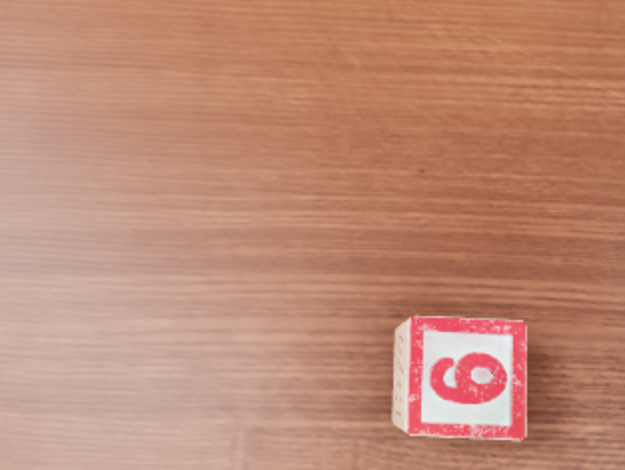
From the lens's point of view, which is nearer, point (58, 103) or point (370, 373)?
point (370, 373)

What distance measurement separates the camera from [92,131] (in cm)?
19.0

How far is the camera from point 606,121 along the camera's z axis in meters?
0.19

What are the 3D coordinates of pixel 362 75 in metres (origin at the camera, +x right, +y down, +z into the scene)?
(0.016, -0.050, 0.192)

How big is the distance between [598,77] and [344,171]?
8.6 cm

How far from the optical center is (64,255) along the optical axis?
0.589 feet

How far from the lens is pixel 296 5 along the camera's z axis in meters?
0.20

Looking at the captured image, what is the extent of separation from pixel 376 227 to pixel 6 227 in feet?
0.38

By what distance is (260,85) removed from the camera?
0.630ft

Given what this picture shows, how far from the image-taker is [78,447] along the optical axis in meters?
0.17

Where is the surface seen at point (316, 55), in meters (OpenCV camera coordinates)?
(0.001, -0.056, 0.194)

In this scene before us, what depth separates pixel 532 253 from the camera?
17.6 centimetres

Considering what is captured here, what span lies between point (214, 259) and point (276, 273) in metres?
0.02

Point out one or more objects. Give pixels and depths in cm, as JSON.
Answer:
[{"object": "cube", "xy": [468, 391], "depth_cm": 13.7}]

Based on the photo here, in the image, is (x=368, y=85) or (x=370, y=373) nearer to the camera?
(x=370, y=373)

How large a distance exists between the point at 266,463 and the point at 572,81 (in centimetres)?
15.3

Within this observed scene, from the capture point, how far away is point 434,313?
17.2 cm
